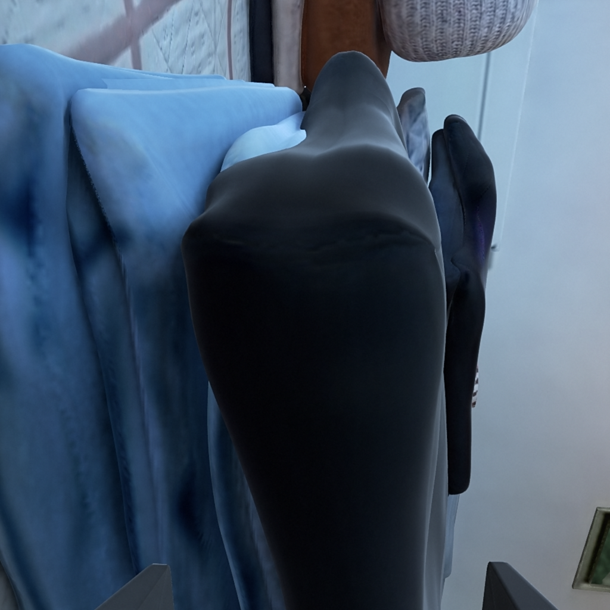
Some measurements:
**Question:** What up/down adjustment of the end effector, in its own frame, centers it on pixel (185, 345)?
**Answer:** 1.4 cm up

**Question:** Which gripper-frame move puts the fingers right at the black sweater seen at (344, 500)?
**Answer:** 0.3 cm to the right, 0.3 cm up, 2.0 cm forward

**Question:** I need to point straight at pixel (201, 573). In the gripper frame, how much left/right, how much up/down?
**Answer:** 3.7 cm to the left, 5.9 cm down

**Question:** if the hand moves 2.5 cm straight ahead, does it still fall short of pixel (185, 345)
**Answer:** yes

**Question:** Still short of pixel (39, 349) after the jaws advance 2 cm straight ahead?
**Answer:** yes

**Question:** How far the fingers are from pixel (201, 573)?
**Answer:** 9.6 cm

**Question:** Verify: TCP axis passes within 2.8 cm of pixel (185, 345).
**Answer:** no

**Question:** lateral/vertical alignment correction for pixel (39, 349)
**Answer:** 6.2 cm to the left, 2.1 cm up

